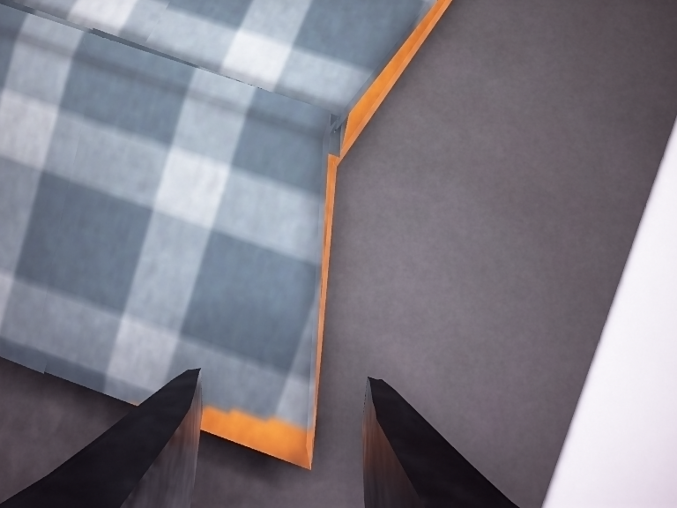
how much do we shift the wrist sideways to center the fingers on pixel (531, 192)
right: 6.3 cm
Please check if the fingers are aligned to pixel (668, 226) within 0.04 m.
nope
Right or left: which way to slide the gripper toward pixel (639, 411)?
right
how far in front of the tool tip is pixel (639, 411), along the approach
3.7 cm
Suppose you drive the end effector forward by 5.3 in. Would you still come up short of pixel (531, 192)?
nope
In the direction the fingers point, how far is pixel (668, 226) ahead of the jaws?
6.5 cm
